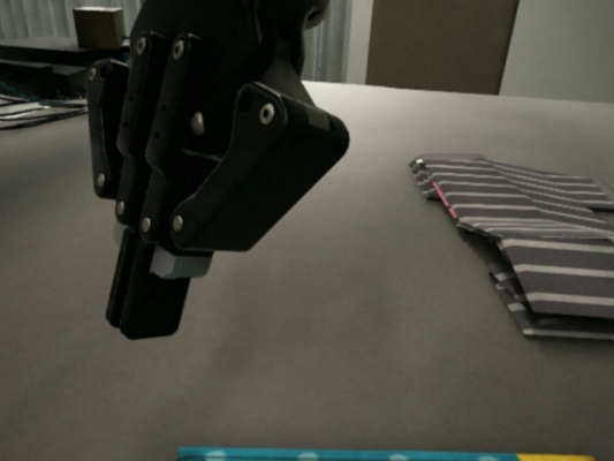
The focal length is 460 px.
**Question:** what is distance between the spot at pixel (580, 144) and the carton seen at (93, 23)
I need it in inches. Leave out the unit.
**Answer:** 37.7

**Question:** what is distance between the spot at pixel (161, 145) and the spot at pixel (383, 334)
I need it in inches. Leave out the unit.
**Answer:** 7.1

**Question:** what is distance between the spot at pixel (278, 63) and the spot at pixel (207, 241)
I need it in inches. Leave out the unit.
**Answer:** 2.2

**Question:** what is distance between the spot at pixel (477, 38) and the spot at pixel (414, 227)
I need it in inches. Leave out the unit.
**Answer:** 57.9

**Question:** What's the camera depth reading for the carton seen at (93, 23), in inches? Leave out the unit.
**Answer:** 38.2

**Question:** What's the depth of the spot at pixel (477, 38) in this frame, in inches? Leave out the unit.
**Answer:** 63.7

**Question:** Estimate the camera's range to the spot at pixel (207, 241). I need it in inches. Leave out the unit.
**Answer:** 5.6

